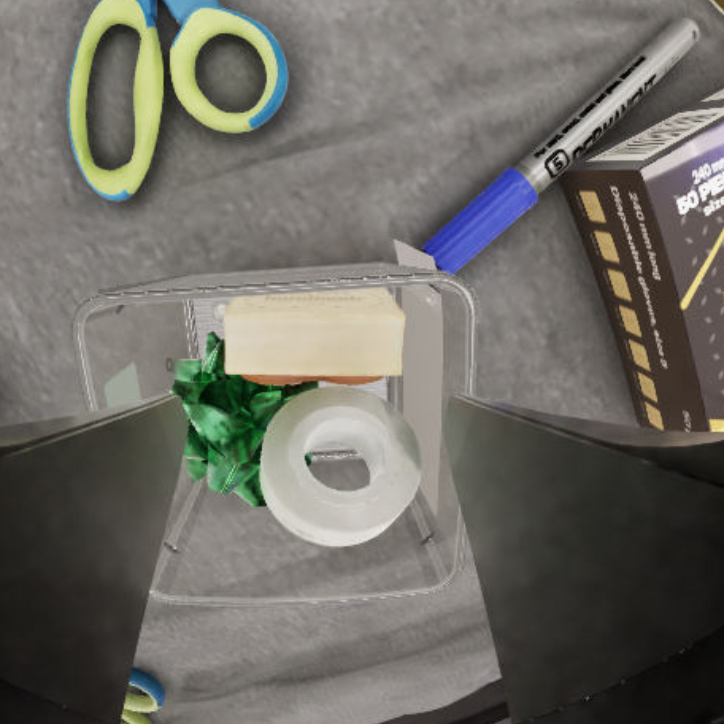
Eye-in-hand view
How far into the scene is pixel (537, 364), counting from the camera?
around 216 mm
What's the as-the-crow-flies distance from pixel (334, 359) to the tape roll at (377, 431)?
around 38 mm
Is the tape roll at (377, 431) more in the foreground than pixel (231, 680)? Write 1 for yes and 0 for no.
1
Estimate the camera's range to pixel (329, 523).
around 154 mm
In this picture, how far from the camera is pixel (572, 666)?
around 58 mm
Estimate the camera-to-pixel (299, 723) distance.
around 279 mm
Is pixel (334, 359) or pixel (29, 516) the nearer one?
pixel (29, 516)
